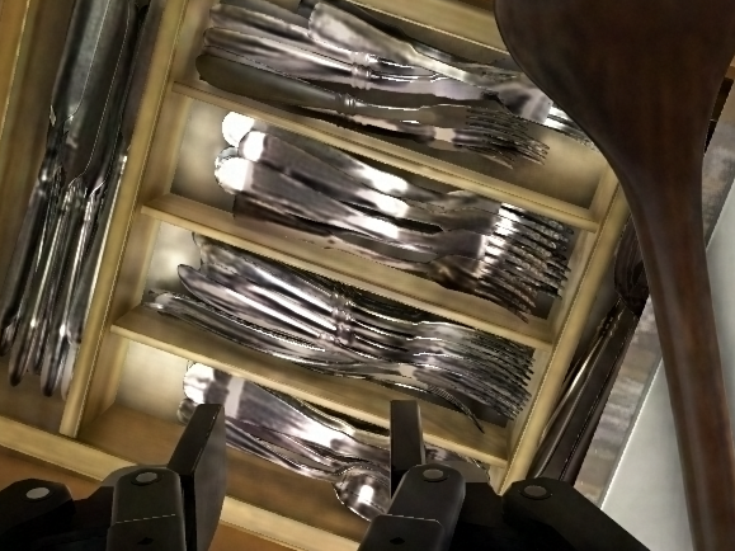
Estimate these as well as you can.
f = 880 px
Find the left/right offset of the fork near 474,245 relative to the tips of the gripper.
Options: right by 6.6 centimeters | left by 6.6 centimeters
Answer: right by 6.6 centimeters
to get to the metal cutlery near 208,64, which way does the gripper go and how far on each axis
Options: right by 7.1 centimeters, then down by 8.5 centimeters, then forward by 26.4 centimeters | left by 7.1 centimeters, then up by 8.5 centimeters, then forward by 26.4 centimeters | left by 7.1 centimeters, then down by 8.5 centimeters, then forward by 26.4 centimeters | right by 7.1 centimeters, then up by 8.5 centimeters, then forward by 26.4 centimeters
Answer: left by 7.1 centimeters, then up by 8.5 centimeters, then forward by 26.4 centimeters
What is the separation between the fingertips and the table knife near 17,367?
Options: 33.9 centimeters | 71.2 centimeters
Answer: 33.9 centimeters
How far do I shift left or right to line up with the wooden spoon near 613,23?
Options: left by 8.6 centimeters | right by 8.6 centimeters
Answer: right by 8.6 centimeters
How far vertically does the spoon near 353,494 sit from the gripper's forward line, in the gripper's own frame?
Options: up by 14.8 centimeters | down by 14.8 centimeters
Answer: down by 14.8 centimeters
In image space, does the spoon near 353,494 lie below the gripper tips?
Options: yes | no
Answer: yes
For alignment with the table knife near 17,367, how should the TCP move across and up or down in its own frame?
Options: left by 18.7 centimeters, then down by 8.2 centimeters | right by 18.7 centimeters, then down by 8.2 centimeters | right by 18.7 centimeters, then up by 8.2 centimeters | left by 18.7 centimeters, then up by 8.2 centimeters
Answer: left by 18.7 centimeters, then down by 8.2 centimeters
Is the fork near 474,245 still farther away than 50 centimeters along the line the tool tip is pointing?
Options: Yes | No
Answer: No
